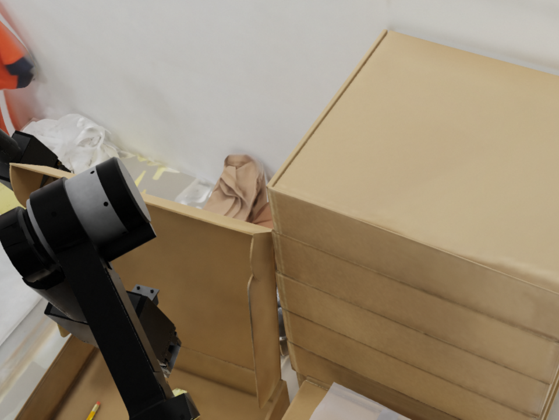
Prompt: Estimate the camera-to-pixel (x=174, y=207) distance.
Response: Approximately 104.9 cm.

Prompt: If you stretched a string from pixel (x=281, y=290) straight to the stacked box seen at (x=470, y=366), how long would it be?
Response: Approximately 27.1 cm.

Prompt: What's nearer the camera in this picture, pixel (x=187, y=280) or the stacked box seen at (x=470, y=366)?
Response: The stacked box seen at (x=470, y=366).

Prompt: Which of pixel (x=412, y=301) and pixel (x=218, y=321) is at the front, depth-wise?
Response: Pixel (x=412, y=301).

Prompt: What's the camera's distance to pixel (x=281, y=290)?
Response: Approximately 111.4 cm.

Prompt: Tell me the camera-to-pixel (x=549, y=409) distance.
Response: Approximately 120.2 cm.

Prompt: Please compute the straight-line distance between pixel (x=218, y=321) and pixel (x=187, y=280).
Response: Approximately 8.6 cm.

